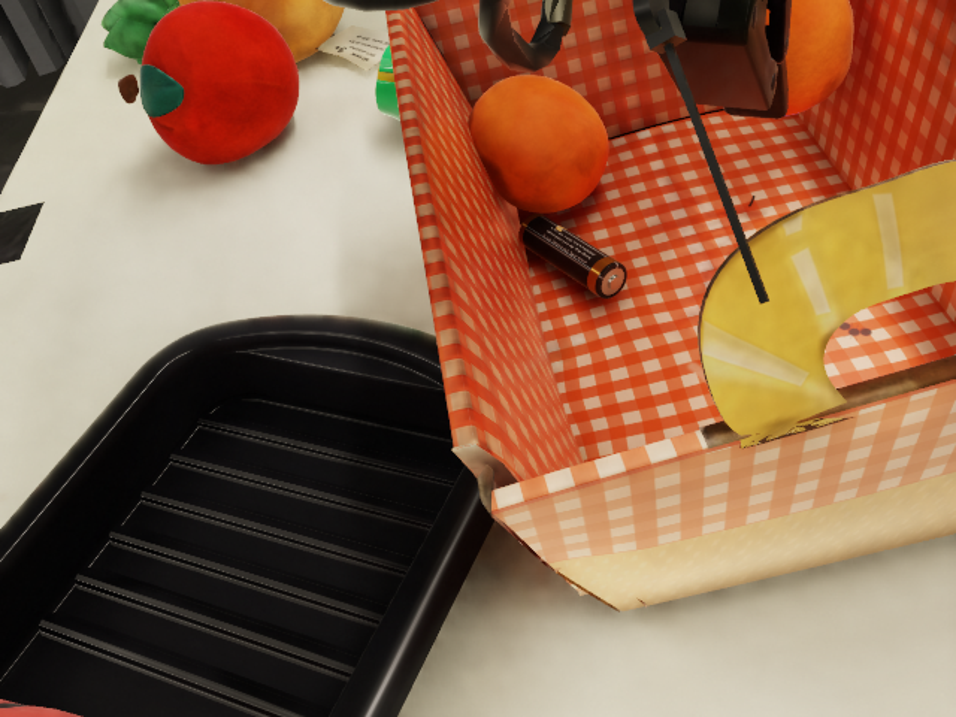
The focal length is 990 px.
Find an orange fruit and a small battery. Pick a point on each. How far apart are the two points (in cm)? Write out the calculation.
Orange fruit: pixel (520, 126), depth ≈ 36.9 cm
Small battery: pixel (578, 253), depth ≈ 36.3 cm
Difference in the image plane ≈ 5.2 cm
Depth difference = 36.9 - 36.3 = 0.6 cm
Total distance = √(difference in the image plane² + depth difference²) = √(5.2² + 0.6²) = 5.2 cm
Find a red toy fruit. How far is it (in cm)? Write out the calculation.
Location: (224, 115)
Edge pixels: (140, 82), (298, 82)
Span in pixels = 298 - 140 = 158 px
Real span ≈ 7.6 cm
Depth = focal length × real span / span in pixels = 990 × 7.6 / 158 = 47.6 cm
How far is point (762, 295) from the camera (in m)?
0.146
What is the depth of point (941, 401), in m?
0.202
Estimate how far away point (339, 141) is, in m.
0.506
